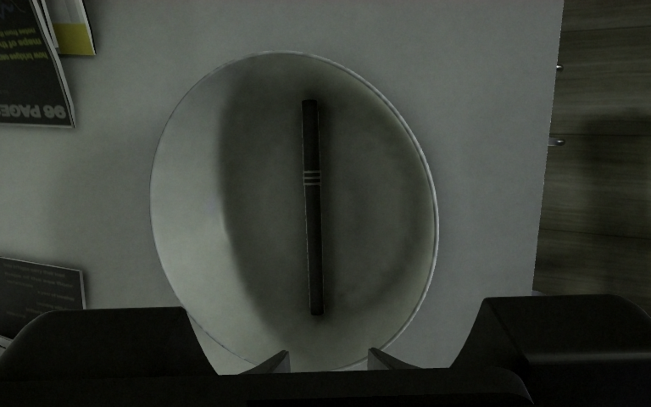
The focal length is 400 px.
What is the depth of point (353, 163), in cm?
25.6
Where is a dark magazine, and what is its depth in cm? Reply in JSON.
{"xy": [44, 8], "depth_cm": 32.3}
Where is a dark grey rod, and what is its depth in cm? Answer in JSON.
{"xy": [316, 281], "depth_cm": 25.3}
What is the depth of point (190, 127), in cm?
24.3
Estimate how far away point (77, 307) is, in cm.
37.9
